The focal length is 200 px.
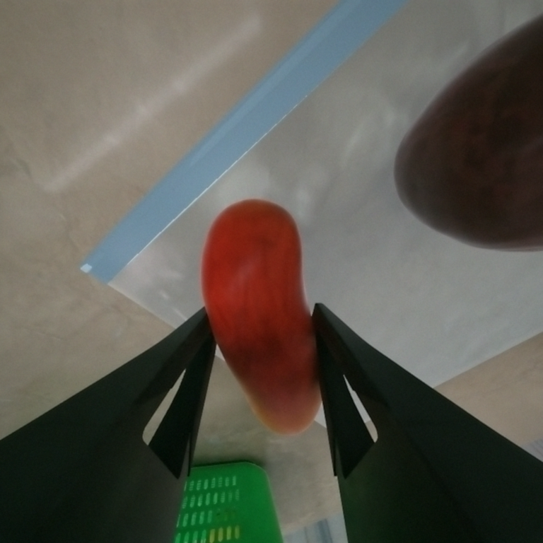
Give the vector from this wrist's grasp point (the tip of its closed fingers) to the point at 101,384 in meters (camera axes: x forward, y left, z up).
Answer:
(-0.054, 0.035, -0.005)

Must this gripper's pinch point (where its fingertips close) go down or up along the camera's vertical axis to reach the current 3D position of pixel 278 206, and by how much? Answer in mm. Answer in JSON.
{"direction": "up", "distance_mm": 41}

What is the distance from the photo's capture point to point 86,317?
128mm

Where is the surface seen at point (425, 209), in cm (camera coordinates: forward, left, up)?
(8.0, -6.2, 2.5)

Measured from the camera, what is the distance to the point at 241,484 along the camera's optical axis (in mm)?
211

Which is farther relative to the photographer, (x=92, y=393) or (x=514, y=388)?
(x=514, y=388)

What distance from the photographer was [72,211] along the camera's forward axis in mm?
100

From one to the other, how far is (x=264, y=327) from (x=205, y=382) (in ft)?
0.14

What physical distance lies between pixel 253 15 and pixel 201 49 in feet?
0.08

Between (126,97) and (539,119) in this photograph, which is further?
(126,97)

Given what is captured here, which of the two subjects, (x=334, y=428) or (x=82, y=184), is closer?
(x=334, y=428)

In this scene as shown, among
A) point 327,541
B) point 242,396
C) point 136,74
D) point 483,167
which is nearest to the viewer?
point 483,167

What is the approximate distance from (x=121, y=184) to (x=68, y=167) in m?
0.02

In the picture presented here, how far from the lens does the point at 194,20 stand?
76mm

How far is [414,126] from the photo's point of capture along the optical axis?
7.6 cm

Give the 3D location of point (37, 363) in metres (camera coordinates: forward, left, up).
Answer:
(0.140, 0.164, -0.064)

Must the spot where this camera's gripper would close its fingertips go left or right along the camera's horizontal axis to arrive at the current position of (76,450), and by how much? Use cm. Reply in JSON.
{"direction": "left", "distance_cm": 2.8}

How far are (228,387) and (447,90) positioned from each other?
0.724ft

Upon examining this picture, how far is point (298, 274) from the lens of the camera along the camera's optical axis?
0.212 ft

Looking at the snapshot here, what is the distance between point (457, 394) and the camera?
23.3cm

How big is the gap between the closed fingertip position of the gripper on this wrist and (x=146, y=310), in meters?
0.09

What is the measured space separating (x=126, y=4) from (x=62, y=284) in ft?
0.44

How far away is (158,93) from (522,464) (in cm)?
14.6

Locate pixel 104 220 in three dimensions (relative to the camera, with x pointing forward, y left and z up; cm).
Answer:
(10.4, 8.7, 2.6)

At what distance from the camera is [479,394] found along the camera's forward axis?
0.24 m

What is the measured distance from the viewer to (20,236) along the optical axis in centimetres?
10.3

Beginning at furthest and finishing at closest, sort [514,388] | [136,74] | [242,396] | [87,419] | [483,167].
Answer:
[514,388], [242,396], [136,74], [483,167], [87,419]
